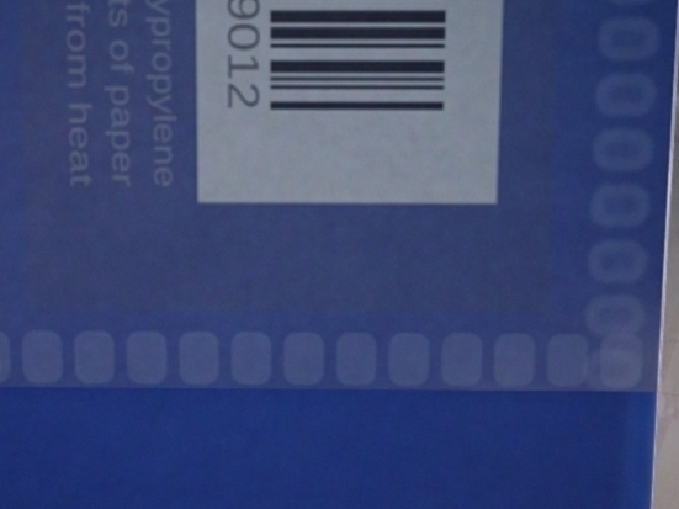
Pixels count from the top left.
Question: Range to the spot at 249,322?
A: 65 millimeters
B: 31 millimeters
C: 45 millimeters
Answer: C

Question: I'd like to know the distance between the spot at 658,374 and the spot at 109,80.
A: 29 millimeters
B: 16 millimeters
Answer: A

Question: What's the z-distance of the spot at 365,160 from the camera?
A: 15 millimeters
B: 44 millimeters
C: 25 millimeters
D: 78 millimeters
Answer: B

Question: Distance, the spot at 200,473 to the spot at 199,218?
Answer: 12 millimeters

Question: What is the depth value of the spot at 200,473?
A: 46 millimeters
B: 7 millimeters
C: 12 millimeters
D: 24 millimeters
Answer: A

